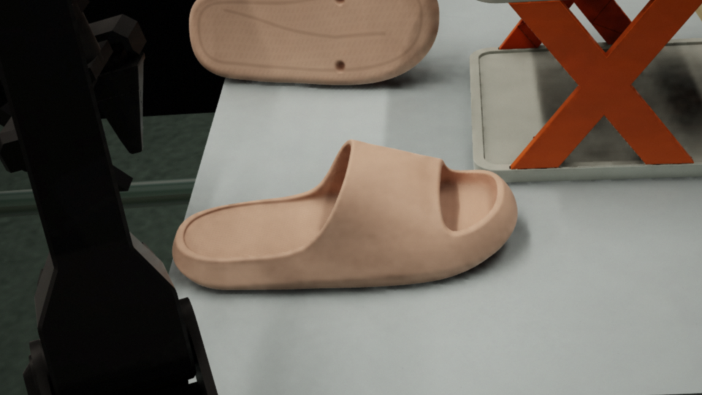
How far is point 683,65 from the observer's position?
0.993 metres

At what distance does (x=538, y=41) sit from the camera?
104.4 centimetres

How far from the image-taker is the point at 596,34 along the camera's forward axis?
43.21 inches

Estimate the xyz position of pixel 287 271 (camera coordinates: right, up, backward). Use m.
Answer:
(-0.046, -0.053, -0.752)

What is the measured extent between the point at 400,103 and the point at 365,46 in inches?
2.64

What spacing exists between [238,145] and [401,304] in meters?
0.289

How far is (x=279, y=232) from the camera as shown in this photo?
30.93 inches

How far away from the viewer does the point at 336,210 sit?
2.412 ft

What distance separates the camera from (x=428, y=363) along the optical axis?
0.684 meters

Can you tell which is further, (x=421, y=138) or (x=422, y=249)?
(x=421, y=138)

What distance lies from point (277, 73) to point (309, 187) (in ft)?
0.673

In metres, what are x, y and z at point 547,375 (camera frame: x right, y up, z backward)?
(0.125, -0.114, -0.665)

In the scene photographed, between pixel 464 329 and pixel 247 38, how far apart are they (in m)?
0.457

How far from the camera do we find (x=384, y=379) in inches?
26.56

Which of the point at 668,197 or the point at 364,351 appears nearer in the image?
the point at 364,351

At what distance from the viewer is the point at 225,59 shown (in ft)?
3.480

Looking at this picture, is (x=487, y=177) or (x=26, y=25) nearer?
(x=26, y=25)
